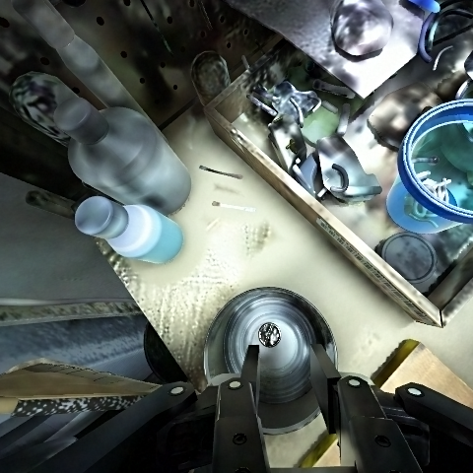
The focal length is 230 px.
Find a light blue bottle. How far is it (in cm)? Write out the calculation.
Position in the image: (164, 233)
Endpoints: (135, 259), (160, 212)
Size in the image = √((160 - 135)² + (259 - 212)²) = 53 px
Real size ≈ 3.8 cm
Depth = focal length · real size / size in the image = 230 · 3.8 / 53 = 16.5 cm
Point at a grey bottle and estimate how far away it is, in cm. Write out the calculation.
Position in the image: (153, 170)
Endpoints: (101, 191), (142, 115)
Size in the image = √((142 - 101)² + (191 - 115)²) = 86 px
Real size ≈ 5.8 cm
Depth = focal length · real size / size in the image = 230 · 5.8 / 86 = 15.5 cm
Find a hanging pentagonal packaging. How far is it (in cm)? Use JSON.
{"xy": [6, 392], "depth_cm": 8.5}
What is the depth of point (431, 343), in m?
0.169
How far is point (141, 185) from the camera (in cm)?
16.3
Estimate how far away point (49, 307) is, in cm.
39.3
